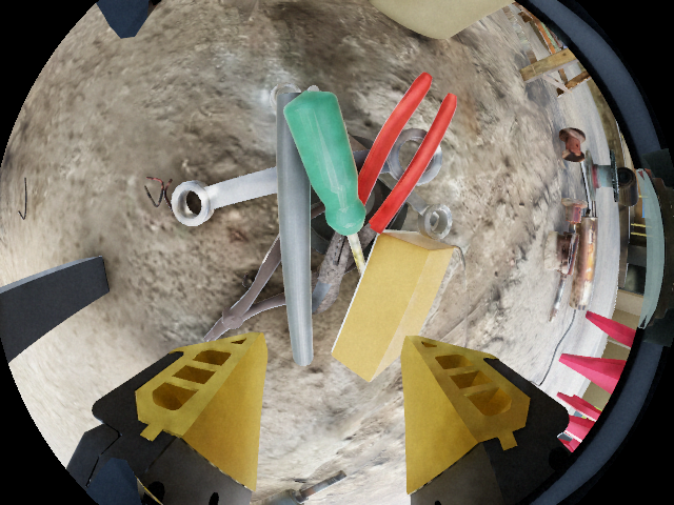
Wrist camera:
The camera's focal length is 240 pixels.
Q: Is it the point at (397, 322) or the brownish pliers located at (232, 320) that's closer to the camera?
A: point at (397, 322)
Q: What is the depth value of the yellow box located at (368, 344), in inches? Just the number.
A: 8.0
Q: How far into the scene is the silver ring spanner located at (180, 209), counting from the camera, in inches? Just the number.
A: 7.6
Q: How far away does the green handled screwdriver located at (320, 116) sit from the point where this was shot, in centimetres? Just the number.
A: 11.1
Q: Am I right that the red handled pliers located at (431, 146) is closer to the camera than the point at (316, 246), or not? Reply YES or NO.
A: YES.
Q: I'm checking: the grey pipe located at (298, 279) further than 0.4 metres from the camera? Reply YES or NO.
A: NO.
